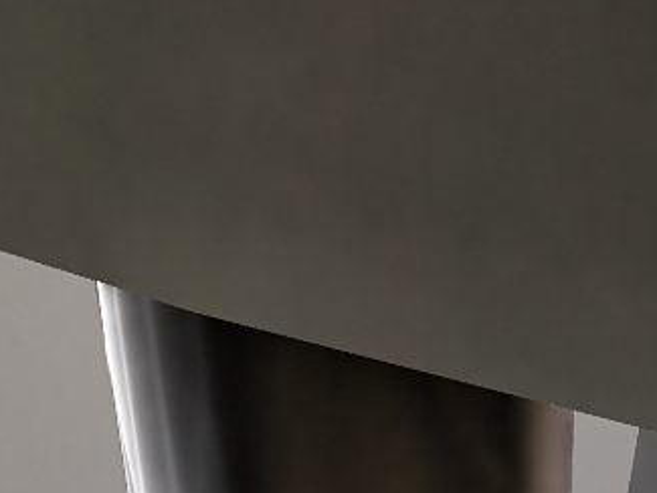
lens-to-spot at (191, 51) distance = 2.5 in
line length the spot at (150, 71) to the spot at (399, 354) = 0.7 in
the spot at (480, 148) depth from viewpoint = 2.4 in
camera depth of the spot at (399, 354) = 2.7 in
